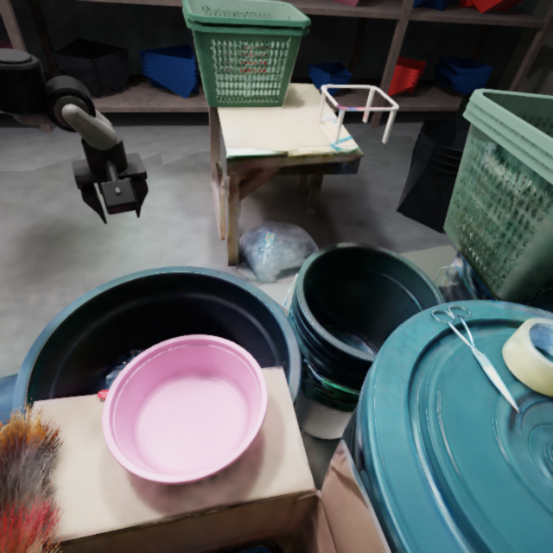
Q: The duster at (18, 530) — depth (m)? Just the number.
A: 0.47
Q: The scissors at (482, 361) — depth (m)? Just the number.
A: 0.51
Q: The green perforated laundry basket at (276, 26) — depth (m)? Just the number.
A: 1.33
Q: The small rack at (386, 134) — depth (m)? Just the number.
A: 1.39
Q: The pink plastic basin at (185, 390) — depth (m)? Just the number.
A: 0.67
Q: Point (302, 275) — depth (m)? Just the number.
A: 0.86
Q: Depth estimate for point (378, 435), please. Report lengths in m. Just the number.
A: 0.43
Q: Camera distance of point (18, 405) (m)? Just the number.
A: 0.65
